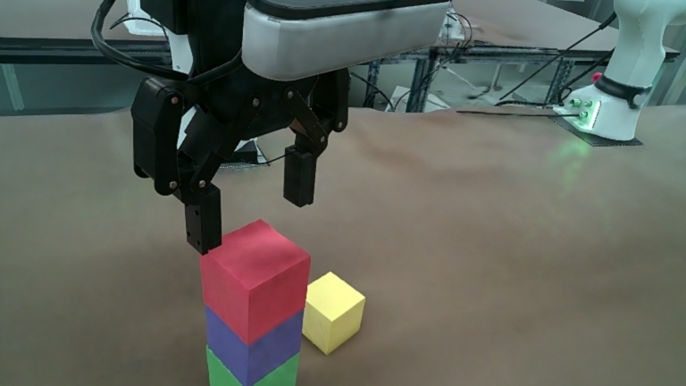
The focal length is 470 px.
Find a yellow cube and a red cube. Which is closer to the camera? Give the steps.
Yellow cube: pixel (339, 304), depth ≈ 55.6 cm
Red cube: pixel (231, 272), depth ≈ 33.3 cm
Depths: 33.3 < 55.6
Answer: red cube
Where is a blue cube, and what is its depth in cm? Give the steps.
Location: (272, 342)
Endpoints: (208, 344), (299, 348)
Size in pixels = √((299 - 208)² + (348 - 344)²) = 91 px
Physical size ≈ 8.0 cm
Distance = focal length · physical size / size in pixels = 470 · 8.0 / 91 = 41.3 cm
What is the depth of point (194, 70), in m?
0.262
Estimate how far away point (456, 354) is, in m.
0.588
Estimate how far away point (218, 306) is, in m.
0.365
